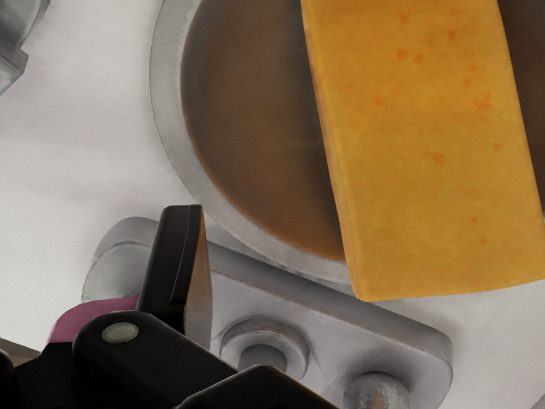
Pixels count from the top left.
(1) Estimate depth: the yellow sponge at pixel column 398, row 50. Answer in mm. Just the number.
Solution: 243
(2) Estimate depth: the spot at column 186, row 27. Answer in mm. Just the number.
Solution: 297
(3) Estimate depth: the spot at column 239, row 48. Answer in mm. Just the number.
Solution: 347
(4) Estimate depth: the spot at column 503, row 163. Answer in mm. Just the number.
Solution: 255
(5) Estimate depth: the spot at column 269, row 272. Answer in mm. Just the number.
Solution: 361
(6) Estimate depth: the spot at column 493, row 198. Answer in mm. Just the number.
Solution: 259
